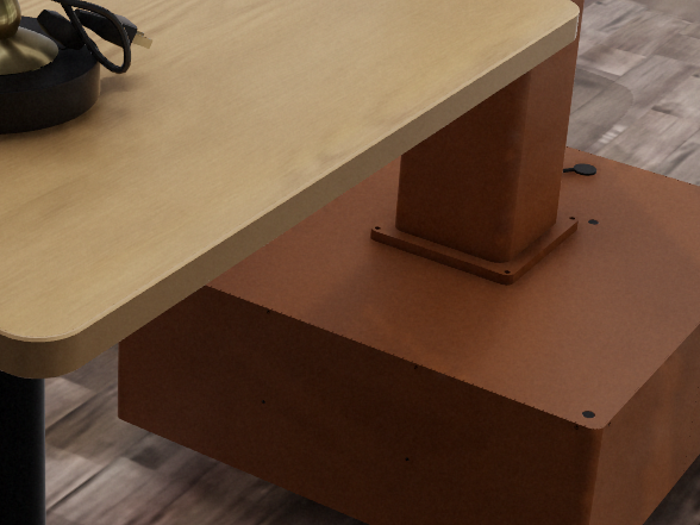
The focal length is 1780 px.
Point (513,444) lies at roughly 1.69 m from the camera.
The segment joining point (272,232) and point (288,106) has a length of 0.14 m.
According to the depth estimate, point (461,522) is 1.76 m from the camera.
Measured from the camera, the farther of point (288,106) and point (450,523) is point (450,523).
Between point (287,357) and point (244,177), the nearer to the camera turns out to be point (244,177).
